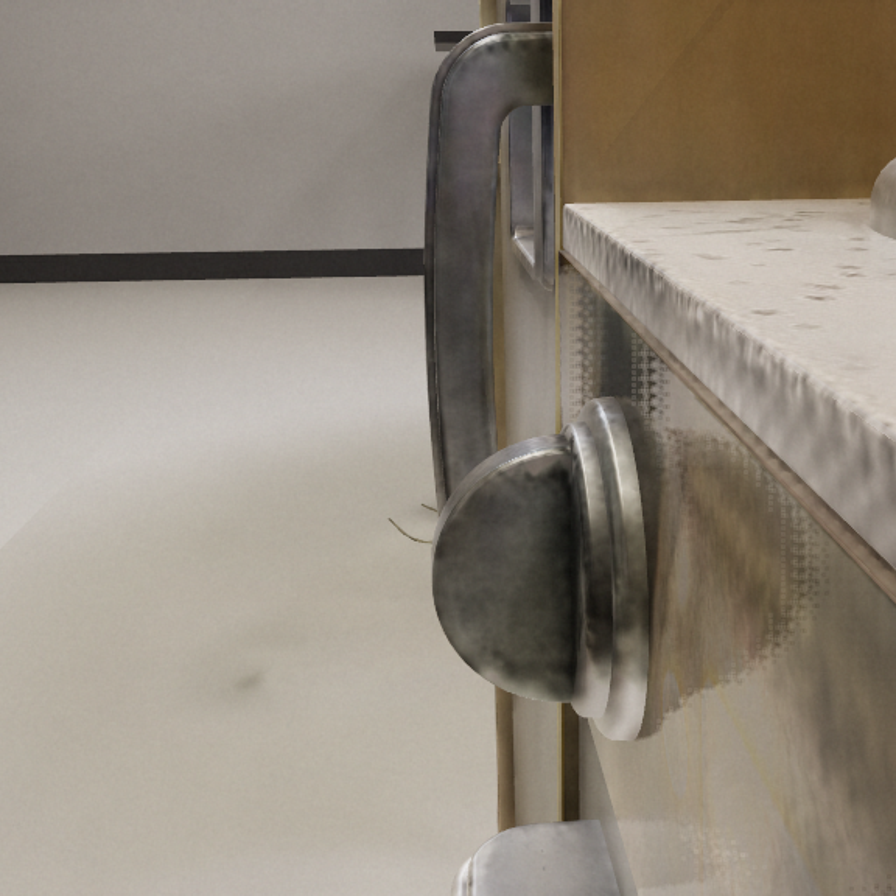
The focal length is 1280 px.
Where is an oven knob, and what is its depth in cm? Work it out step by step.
Position in the image: (504, 567)
Edge pixels: (521, 441), (521, 696)
Size in the image = 696 − 441 = 255 px
Physical size ≈ 4.2 cm
Depth = focal length × physical size / size in the image = 1280 × 4.2 / 255 = 21.1 cm
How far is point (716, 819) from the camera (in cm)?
14.4
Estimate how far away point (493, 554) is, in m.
0.203
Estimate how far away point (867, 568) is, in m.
0.092
